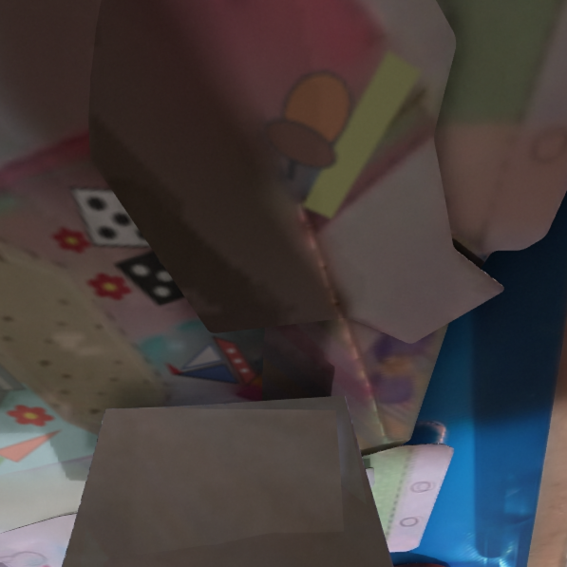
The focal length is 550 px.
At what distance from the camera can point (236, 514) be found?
95mm

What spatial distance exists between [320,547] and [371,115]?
6.8cm

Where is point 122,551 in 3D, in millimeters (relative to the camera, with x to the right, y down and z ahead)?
(-27, 45, 91)

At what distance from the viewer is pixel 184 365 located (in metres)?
0.11

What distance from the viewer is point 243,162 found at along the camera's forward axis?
0.08 metres

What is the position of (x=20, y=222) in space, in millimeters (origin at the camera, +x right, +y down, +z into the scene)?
(-41, -9, 84)

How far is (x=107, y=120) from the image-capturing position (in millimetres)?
73

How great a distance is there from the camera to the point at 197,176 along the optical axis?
3.12 inches

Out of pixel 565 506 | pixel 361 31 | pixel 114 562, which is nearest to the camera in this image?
pixel 361 31

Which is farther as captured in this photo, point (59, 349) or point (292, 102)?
point (59, 349)

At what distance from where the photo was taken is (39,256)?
0.09 meters

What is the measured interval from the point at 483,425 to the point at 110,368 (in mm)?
97

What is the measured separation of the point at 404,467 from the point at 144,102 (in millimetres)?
116

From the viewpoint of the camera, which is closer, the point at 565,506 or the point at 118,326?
the point at 118,326

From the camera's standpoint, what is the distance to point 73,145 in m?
0.07

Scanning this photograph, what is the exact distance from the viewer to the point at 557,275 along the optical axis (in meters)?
0.11

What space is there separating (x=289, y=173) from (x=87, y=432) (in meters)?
0.09

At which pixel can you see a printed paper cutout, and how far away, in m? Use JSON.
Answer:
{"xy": [309, 132], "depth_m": 0.074}
